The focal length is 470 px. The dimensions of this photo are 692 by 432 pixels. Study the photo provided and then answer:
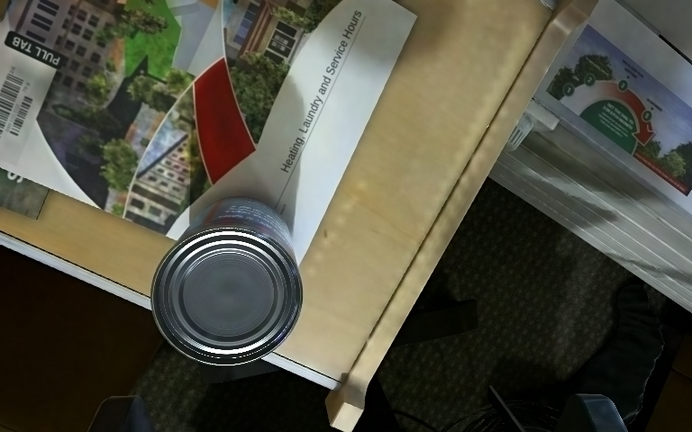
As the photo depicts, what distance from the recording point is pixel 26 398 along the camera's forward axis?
0.372m

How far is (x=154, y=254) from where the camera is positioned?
33.5 centimetres

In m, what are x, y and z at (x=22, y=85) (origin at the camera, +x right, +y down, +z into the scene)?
(-0.208, -0.084, 0.299)

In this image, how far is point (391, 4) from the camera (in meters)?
0.331

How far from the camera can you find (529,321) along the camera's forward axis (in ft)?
3.920

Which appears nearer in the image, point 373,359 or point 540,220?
point 373,359

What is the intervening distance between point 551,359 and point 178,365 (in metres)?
0.939

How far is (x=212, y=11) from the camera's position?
31.1 centimetres

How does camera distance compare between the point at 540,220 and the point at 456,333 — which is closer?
the point at 456,333

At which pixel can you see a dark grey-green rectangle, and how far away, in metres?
(21,190), 0.311 metres

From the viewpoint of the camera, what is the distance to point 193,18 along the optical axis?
310mm

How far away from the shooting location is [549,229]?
3.810ft

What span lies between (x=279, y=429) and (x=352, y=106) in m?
1.007

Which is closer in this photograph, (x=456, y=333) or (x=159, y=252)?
(x=159, y=252)

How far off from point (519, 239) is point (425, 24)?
91.4cm

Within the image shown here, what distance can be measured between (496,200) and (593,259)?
0.320m

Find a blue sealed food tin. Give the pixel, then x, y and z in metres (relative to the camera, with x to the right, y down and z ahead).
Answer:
(212,283), at (-0.067, 0.034, 0.233)

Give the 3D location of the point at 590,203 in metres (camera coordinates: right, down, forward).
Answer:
(0.365, -0.018, 0.694)

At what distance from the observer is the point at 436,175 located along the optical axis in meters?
0.360
